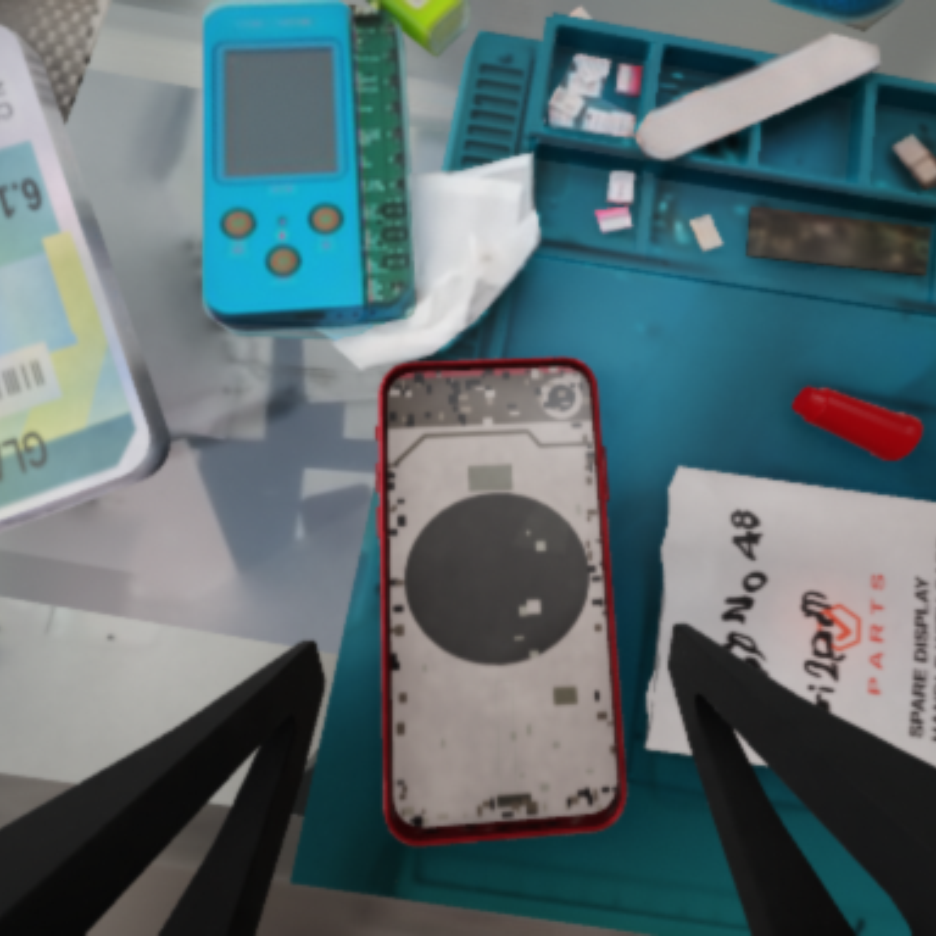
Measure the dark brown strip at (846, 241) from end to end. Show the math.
True size ≈ 6.7 cm
Edges: (748, 231), (928, 251)
Apparent size = √((928 − 748)² + (251 − 231)²) = 181 px
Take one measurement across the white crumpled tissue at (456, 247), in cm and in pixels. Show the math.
True size ≈ 7.8 cm
Edges: (403, 363), (497, 161)
Apparent size = √((497 − 403)² + (363 − 161)²) = 223 px
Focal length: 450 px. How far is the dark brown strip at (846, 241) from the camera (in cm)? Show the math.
Depth = focal length × true size ÷ apparent size = 450 × 6.7 ÷ 181 = 16.7 cm
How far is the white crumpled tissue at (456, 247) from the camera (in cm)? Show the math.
Depth = focal length × true size ÷ apparent size = 450 × 7.8 ÷ 223 = 15.7 cm
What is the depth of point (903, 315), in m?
0.163
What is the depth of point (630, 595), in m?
0.147
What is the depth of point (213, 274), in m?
0.145
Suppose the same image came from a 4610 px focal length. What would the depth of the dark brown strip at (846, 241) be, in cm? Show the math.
Depth = focal length × true size ÷ apparent size = 4610 × 6.7 ÷ 181 = 170.6 cm
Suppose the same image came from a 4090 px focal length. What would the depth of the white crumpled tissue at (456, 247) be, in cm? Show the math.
Depth = focal length × true size ÷ apparent size = 4090 × 7.8 ÷ 223 = 143.1 cm
